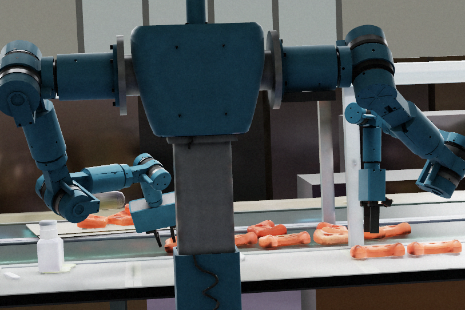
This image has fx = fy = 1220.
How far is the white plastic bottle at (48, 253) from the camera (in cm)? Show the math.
True span ≈ 8.3 cm
Opposite edges: (48, 239), (50, 272)
Apparent span = √((50 - 48)² + (272 - 239)²) = 33 px
Depth = focal length × true span / apparent span = 1220 × 8.3 / 33 = 306.8 cm
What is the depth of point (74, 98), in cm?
265.0
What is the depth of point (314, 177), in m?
5.253
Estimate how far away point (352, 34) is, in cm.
276.7
